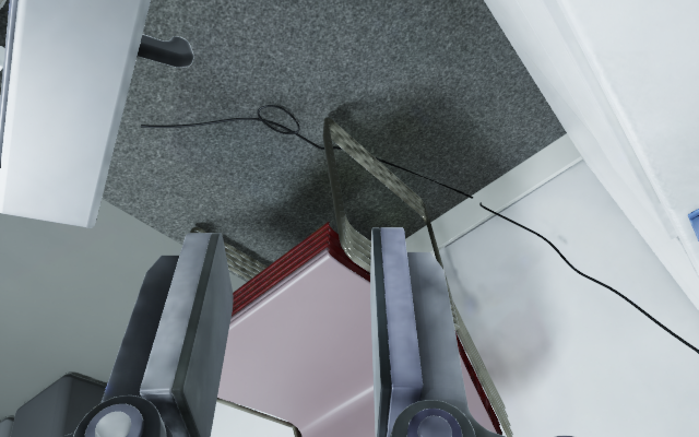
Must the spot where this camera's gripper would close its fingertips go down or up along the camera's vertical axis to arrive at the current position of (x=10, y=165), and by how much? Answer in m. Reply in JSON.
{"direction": "up", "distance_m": 0.021}

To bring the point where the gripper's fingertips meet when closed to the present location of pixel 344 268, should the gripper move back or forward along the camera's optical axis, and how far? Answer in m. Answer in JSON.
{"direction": "forward", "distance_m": 0.992}

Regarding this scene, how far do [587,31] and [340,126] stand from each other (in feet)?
3.78

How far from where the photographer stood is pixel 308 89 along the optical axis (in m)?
1.47

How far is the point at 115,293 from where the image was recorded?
1.85 metres

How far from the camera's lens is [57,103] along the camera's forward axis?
0.411 ft

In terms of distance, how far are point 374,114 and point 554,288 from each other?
2.183ft

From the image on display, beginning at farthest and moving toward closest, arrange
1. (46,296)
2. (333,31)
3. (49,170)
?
(46,296) → (333,31) → (49,170)

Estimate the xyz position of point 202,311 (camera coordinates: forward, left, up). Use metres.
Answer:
(0.101, 0.025, -0.016)

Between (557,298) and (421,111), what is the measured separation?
2.008 ft

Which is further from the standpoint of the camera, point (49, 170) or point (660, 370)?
point (660, 370)

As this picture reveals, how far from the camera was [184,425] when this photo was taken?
0.314 ft

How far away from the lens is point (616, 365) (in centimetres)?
135.5

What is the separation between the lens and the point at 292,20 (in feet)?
4.38

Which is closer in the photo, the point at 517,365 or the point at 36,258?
the point at 517,365

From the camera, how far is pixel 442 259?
1.82 metres

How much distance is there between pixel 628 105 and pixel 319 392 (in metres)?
1.11

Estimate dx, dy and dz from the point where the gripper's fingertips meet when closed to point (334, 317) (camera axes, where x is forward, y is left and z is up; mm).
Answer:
(1097, 21, -198)

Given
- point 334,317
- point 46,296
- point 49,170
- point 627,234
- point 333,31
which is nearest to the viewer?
point 49,170

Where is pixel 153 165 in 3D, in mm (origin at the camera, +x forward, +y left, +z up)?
(1540, 517, 140)

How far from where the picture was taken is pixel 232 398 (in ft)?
4.48

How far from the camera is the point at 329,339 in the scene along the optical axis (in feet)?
4.18

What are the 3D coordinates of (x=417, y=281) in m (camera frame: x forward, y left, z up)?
(0.109, -0.013, -0.012)

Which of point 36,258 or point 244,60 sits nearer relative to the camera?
point 244,60

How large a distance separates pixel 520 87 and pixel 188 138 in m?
0.90

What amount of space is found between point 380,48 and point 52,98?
4.496ft

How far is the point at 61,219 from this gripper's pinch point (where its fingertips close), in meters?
0.07
